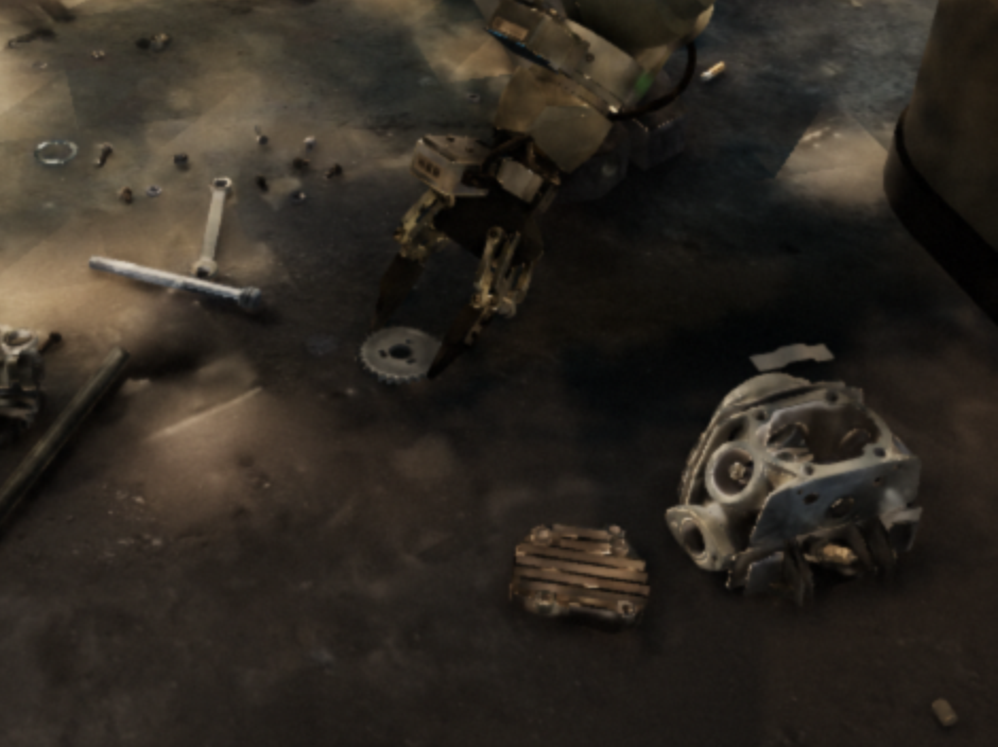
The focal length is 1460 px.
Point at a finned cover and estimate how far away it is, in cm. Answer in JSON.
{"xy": [601, 586], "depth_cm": 92.9}
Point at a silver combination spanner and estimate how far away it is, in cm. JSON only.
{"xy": [207, 251], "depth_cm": 123.1}
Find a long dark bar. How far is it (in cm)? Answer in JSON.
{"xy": [35, 465], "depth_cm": 102.5}
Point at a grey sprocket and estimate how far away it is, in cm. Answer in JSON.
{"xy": [423, 359], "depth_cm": 102.5}
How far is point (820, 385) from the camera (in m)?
0.967
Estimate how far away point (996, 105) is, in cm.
103.0
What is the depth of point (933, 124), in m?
1.110
